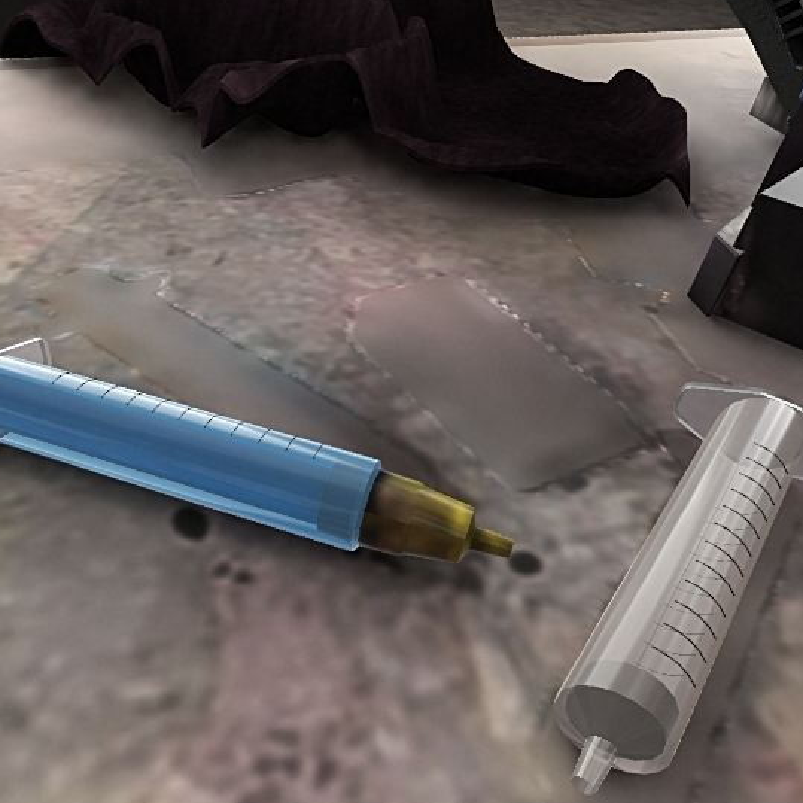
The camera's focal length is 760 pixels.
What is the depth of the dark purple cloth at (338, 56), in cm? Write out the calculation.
Physical span ~ 21.1 cm
Edges: (18, 16), (676, 100)
Span in pixels = sqrt((676 - 18)**2 + (100 - 16)**2) = 663 px
Depth = focal length * physical span / span in pixels = 760 * 21.1 / 663 = 24.2 cm
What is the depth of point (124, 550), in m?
0.12
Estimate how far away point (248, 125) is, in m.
0.24
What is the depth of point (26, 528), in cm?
12.2
